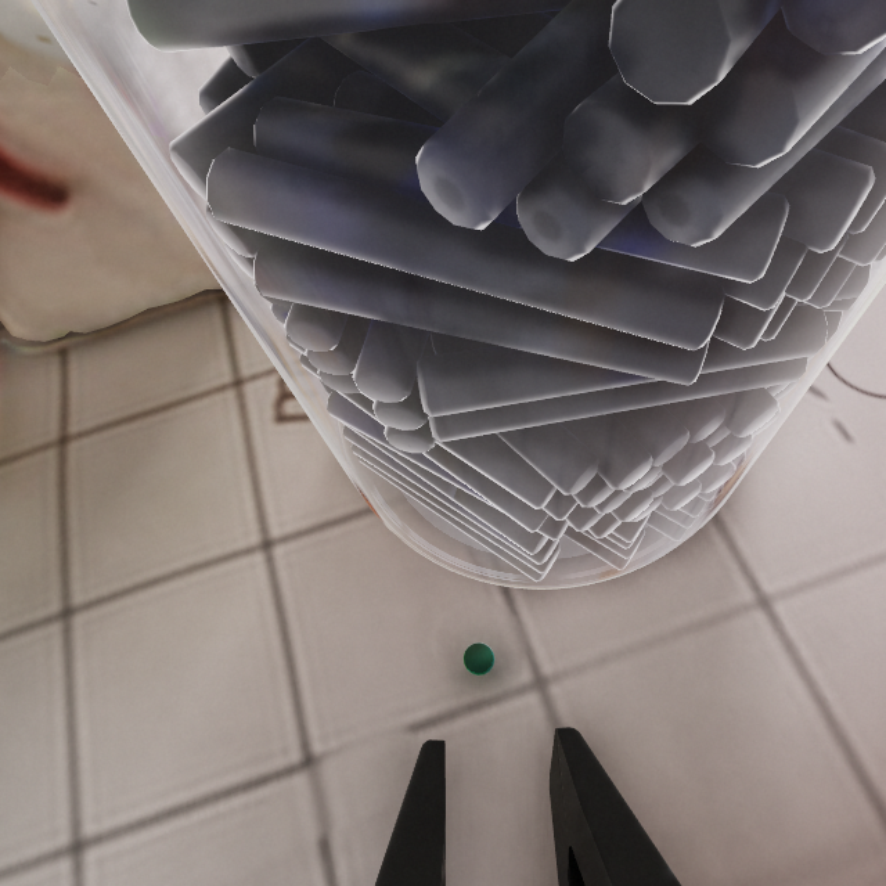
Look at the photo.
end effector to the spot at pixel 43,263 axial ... 0.098 meters.
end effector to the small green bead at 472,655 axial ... 0.028 meters.
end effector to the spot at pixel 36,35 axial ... 0.088 meters.
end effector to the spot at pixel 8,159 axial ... 0.084 meters.
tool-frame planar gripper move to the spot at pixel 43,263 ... Left: 0.110 meters, then up: 0.055 meters.
